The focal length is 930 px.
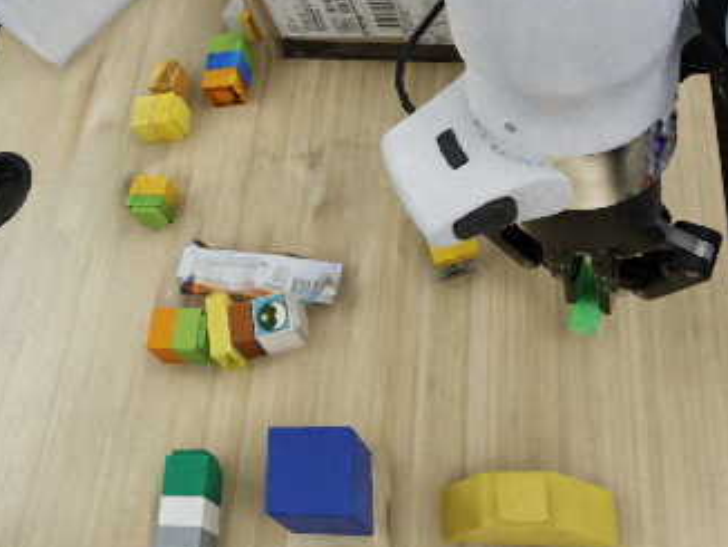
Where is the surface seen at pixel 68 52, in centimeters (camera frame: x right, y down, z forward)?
(-30.0, -22.4, 89.8)

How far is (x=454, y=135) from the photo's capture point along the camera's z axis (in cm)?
44.3

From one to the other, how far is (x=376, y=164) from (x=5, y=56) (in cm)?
44.8

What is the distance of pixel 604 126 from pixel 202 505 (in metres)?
0.380

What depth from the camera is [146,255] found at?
0.773 metres

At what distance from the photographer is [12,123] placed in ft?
2.901

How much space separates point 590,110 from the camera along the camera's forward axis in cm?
38.5

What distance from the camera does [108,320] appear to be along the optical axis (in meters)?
0.753

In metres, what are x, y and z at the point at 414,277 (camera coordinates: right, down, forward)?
(0.034, 0.002, 0.708)

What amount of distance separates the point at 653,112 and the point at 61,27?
2.149 ft

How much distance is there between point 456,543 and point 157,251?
33.0 centimetres

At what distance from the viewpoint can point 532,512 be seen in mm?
575

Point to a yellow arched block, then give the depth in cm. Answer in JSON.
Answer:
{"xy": [532, 501], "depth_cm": 57.7}

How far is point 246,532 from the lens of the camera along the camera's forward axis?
0.652 metres

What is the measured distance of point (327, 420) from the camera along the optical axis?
674mm
